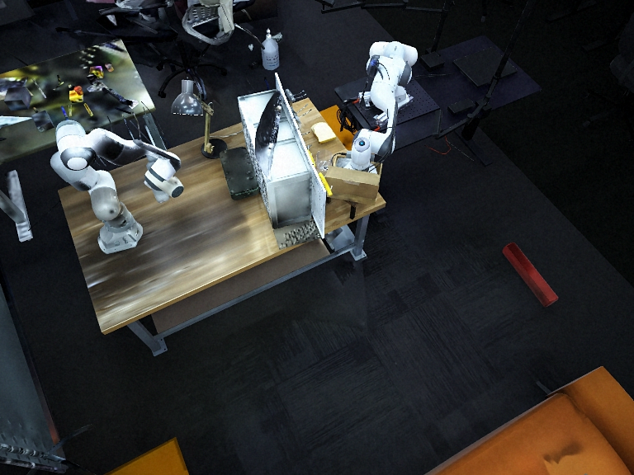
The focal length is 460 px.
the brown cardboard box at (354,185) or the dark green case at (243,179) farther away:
The dark green case
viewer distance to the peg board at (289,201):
2.23m
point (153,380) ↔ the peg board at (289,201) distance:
1.41m
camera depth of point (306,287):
3.02m
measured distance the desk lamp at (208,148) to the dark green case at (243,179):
0.30m
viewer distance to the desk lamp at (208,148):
2.55m
